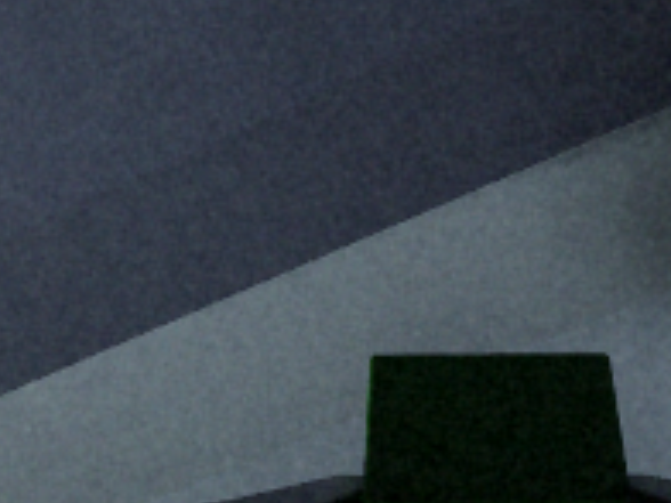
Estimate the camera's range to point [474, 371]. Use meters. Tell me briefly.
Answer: The z-distance from the camera to point [474, 371] is 0.189 meters.
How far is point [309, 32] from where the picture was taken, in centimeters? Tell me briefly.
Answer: The camera is separated from point [309, 32] by 21.1 centimeters.
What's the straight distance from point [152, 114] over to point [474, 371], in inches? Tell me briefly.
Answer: Measured in 3D, the distance from point [152, 114] to point [474, 371] is 2.2 inches.
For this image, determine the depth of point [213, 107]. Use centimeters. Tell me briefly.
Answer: The camera is separated from point [213, 107] by 21.7 centimeters.
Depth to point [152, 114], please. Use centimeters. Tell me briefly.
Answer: From the lens, point [152, 114] is about 21.8 centimeters away.
